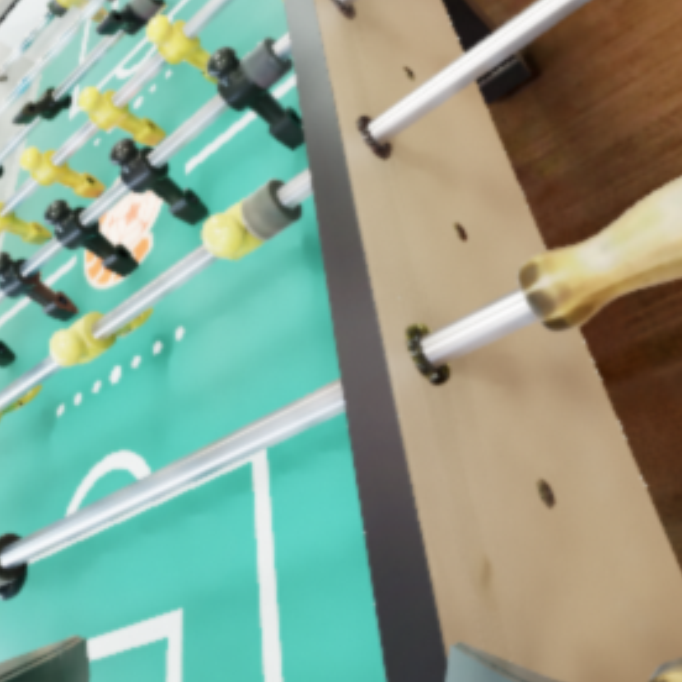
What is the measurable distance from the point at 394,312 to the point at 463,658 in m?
0.20

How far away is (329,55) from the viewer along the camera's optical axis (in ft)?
1.36

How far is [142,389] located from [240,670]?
0.26 metres

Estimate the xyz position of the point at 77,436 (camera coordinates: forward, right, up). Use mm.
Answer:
(665, -256, -85)

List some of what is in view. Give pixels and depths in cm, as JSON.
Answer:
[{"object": "foosball stick", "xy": [562, 292], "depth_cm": 28.3}, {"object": "rod", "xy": [58, 3], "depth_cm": 101.5}]

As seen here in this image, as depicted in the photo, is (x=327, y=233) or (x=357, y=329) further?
(x=327, y=233)

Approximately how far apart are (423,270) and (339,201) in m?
0.06

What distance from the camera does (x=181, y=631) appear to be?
492 mm

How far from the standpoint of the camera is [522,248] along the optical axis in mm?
554

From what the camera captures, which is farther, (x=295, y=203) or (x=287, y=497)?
(x=287, y=497)

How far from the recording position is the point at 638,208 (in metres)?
0.27

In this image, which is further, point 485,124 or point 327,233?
point 485,124

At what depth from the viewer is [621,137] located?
1231 millimetres

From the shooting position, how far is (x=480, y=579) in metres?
0.29

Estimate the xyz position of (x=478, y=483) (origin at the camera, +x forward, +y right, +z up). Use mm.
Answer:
(320, 57, -57)

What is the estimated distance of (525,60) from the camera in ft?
4.68

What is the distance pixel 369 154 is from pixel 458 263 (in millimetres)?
87

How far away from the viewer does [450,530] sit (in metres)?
0.28
